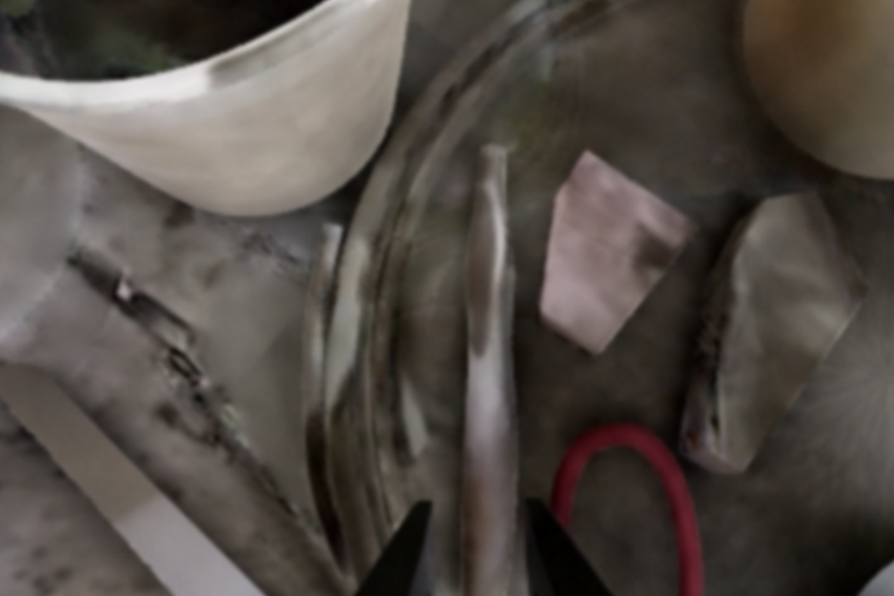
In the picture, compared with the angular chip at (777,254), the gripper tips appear lower.
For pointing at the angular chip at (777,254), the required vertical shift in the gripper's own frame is up.
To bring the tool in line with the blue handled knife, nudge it left.
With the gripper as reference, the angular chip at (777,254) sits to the right.
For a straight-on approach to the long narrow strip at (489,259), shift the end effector 0.3 cm to the right and 3.6 cm up.
